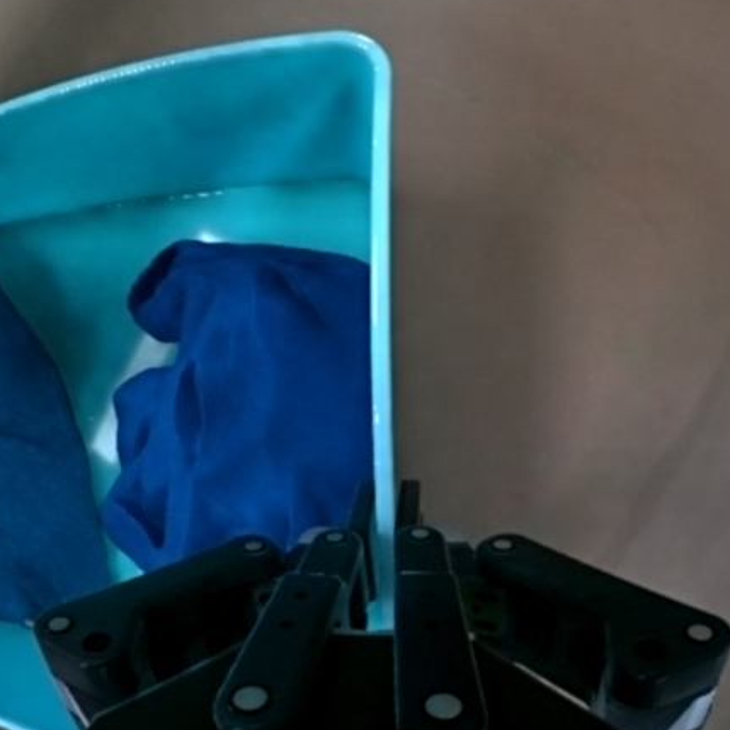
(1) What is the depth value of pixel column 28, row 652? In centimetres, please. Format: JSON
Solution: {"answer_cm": 19.8}
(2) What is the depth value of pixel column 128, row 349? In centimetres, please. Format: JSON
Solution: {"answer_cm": 24.1}
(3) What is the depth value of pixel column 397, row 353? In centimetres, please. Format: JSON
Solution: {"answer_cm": 23.5}
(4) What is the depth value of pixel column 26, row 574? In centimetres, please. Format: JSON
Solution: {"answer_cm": 21.7}
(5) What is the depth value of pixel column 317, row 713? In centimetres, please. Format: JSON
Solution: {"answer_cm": 6.5}
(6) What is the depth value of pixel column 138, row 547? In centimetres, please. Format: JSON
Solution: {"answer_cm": 20.2}
